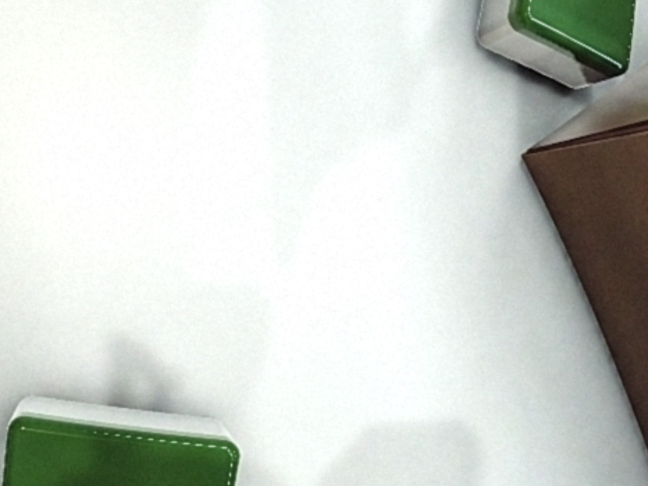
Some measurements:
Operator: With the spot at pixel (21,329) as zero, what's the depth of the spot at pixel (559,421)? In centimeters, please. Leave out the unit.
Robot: 3.9
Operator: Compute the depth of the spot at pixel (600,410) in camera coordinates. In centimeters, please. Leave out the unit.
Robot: 18.2
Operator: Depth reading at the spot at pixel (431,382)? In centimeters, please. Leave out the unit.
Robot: 16.6
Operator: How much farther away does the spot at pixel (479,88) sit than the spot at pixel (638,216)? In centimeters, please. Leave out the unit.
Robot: 2.8
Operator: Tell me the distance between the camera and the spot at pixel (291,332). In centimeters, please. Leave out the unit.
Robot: 15.6
